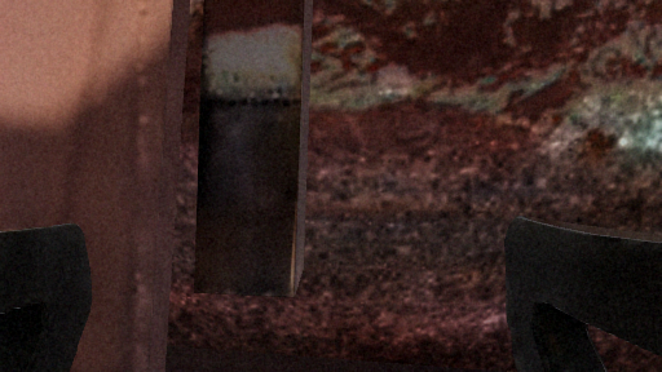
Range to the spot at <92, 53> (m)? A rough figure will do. 0.14
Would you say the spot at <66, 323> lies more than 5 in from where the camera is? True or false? False
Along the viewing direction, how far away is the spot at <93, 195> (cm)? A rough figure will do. 14
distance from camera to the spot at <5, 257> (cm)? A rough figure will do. 7
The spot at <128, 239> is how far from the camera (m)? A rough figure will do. 0.14
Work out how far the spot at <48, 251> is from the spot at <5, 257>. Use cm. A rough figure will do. 1
